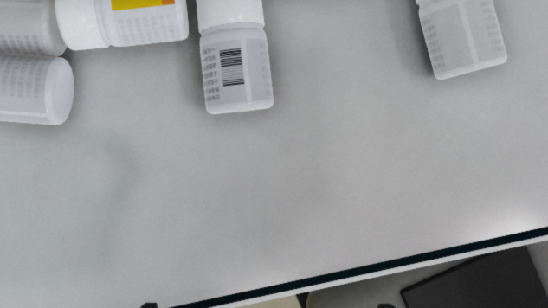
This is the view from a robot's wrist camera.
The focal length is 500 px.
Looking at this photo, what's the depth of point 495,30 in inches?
8.5
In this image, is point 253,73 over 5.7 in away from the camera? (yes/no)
yes
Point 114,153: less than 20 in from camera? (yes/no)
yes
